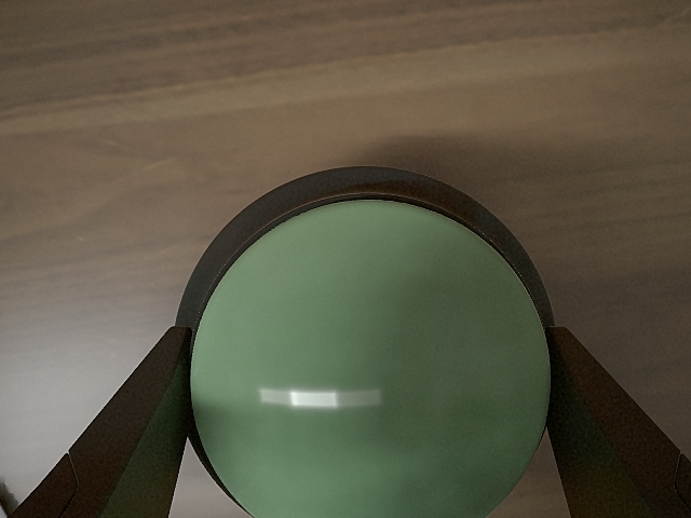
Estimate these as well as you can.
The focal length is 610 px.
I'm checking: the green button @ (392, 354) further than 2 inches from the camera? Yes or no?
=> Yes
How much distance separates the camera from the spot at pixel (189, 212) in inches?
=> 7.9
I'm trying to figure out if the spot at pixel (351, 311) or the spot at pixel (410, 60) is closer to the camera. Which?
=> spot at pixel (351, 311)
Quick check: how far is the green button @ (392, 354) from the spot at pixel (189, 212) in inches?
=> 4.5
What is the depth value of the spot at pixel (298, 487) in inches?
=> 4.3
Kindly provide the distance between the spot at pixel (173, 409) and the spot at pixel (351, 311). Give it in inches.
=> 1.6
What's the camera's distance to the spot at pixel (173, 409) in inches?
=> 4.6
Could you work out the distance between the spot at pixel (61, 512) and the spot at pixel (376, 141) in inches?
=> 5.7
